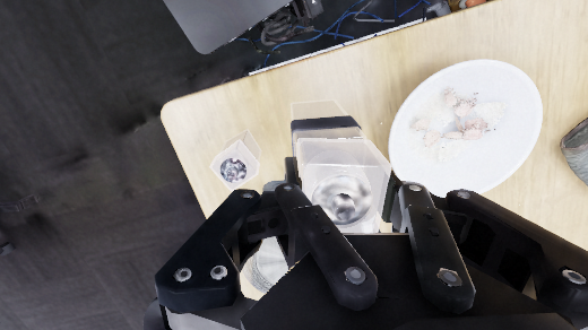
(1) Which of these two is further from the camera: the small clear block at (242, 149), point (508, 193)?
Solution: Point (508, 193)
(2) What distance separates point (135, 166) from the camera? I need it in inches.
Solution: 47.2 inches
(3) The small clear block at (242, 149) is how far from the rice at (442, 152)? I need it in inches.
Solution: 9.8 inches
(4) Compute the norm of the vector from the white bowl at (456, 174) to point (210, 69). I need it in inches.
Solution: 37.2 inches
(5) How far from the camera would you say point (11, 232) is? I need it in inches.
Solution: 51.2 inches
(6) Compute the depth difference, the rice at (442, 152) minus point (300, 227). I need it in inches.
Solution: 10.6 inches
(7) Now find how far point (120, 323) is from point (300, 227). I need it in inches.
Solution: 79.0 inches
